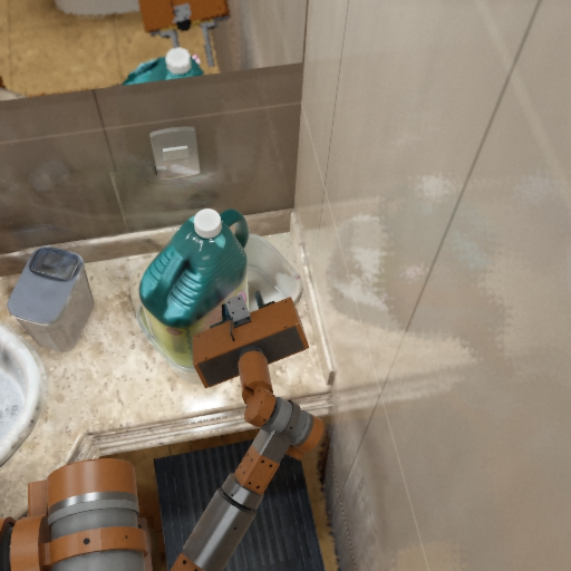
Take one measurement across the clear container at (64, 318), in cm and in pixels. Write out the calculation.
Real span ~ 12.9 cm
Opposite edges: (34, 340), (93, 299)
Apparent span = sqrt((93 - 34)**2 + (340 - 299)**2) = 72 px
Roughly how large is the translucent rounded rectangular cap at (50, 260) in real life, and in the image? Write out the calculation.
Real span ~ 6.9 cm
Opposite edges: (36, 257), (74, 267)
Apparent span = sqrt((74 - 36)**2 + (267 - 257)**2) = 39 px
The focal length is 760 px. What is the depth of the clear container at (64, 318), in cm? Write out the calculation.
Depth = focal length * real span / apparent span = 760 * 12.9 / 72 = 136.2 cm
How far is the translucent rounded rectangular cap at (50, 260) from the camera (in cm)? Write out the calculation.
Depth = focal length * real span / apparent span = 760 * 6.9 / 39 = 134.5 cm
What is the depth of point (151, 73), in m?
1.081
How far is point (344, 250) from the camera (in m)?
1.062
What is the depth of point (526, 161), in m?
0.469
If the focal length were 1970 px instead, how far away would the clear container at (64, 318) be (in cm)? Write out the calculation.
Depth = focal length * real span / apparent span = 1970 * 12.9 / 72 = 353.0 cm
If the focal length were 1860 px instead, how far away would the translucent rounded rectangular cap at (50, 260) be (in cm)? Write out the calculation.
Depth = focal length * real span / apparent span = 1860 * 6.9 / 39 = 329.1 cm
